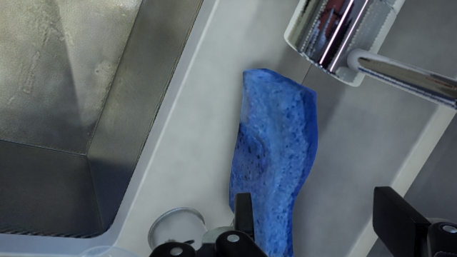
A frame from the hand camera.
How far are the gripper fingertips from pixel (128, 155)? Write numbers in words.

one hundred sixty-two millimetres

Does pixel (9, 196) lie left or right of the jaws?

left

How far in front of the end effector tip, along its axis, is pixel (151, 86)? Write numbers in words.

one hundred nineteen millimetres

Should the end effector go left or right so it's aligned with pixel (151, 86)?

left

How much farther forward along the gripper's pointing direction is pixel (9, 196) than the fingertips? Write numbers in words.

one hundred three millimetres

